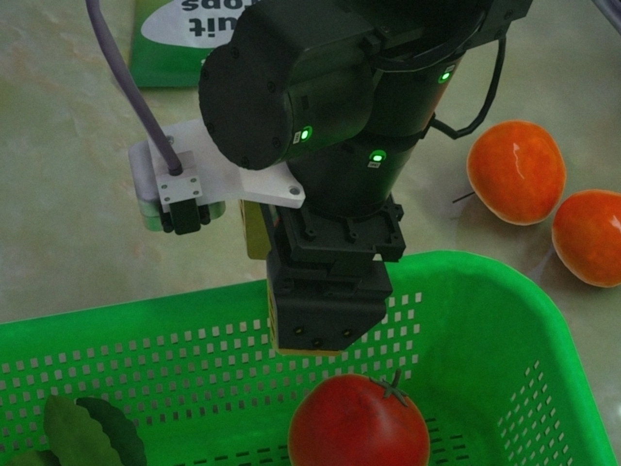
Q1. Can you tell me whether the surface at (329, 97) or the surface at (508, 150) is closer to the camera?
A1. The surface at (329, 97)

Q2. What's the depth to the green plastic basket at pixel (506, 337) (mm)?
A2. 946 millimeters

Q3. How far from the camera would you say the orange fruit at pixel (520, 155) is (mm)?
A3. 1037 millimeters

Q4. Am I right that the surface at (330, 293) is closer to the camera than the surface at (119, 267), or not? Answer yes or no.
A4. Yes

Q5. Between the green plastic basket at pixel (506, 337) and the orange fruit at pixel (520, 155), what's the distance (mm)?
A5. 137 millimeters

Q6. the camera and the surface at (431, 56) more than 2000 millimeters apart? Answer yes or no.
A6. No

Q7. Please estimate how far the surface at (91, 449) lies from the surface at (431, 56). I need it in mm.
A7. 287 millimeters

